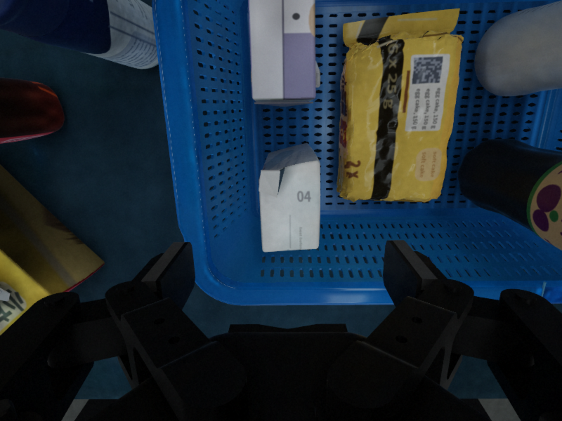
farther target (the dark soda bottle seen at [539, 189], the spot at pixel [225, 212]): spot at pixel [225, 212]
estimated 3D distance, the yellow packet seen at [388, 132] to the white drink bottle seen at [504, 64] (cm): 10
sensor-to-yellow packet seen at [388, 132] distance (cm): 26
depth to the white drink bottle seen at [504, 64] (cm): 25
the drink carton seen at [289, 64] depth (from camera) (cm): 22
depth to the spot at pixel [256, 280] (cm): 26
